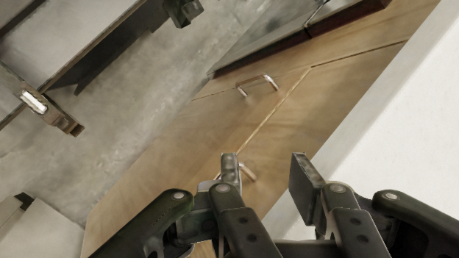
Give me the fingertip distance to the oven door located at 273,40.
About 17.4 inches.
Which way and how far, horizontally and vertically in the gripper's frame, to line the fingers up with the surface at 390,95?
It's 3.4 inches to the right and 1.3 inches up in the gripper's frame.
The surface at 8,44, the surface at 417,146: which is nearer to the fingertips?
It's the surface at 417,146 that's closer.
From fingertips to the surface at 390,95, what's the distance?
approx 4.0 inches
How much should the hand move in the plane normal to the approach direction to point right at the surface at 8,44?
To line the gripper up with the surface at 8,44 in its own frame, it should move 7.4 inches to the left and 2.5 inches up.
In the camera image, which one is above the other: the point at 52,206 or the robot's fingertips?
The robot's fingertips appear above the point at 52,206 in the camera image.
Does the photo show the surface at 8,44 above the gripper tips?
Yes.
